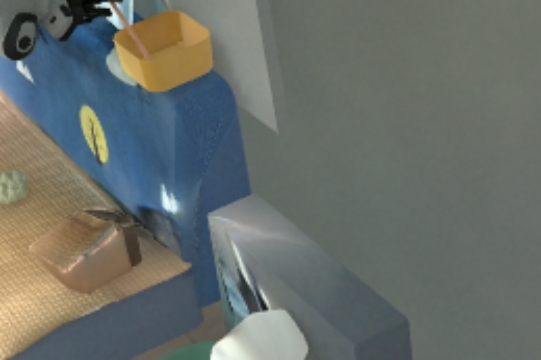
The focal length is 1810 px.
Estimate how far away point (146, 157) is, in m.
4.21
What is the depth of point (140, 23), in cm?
414.9
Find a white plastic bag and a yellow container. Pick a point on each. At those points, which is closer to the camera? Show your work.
White plastic bag: at (279, 350), depth ≈ 376.4 cm
Yellow container: at (171, 32), depth ≈ 418.6 cm
Comparison: 376.4 < 418.6
Closer to the camera: white plastic bag
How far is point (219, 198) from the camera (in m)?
4.14
